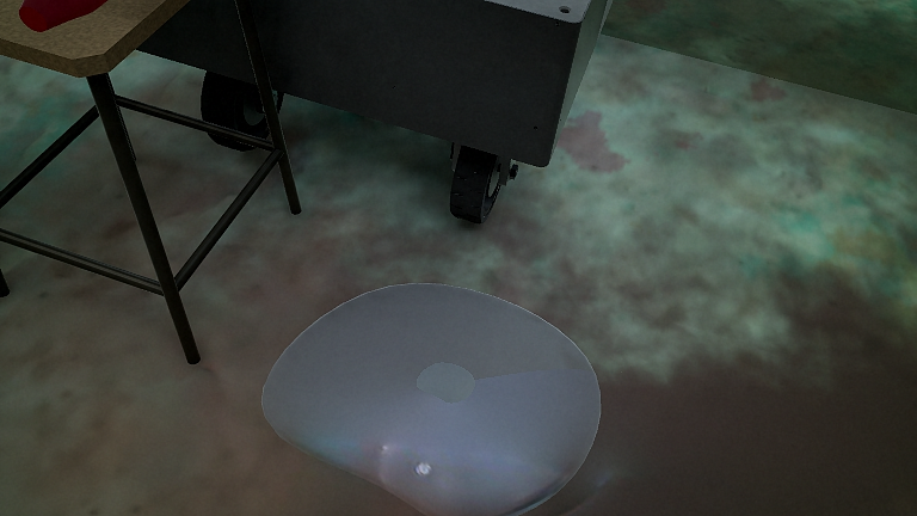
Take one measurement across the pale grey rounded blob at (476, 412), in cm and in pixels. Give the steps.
True size ≈ 32.6 cm
Opposite edges: (309, 326), (580, 466)
Apparent size = sqrt((580 - 309)^2 + (466 - 326)^2) = 305 px
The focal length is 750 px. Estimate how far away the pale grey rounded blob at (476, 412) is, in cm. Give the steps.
Distance from the camera = focal length * true size / apparent size = 750 * 32.6 / 305 = 80.2 cm
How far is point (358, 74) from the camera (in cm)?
86.7
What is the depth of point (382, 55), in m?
0.836
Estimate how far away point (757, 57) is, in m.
1.423
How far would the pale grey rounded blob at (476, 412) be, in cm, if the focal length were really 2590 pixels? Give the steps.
Distance from the camera = focal length * true size / apparent size = 2590 * 32.6 / 305 = 276.8 cm
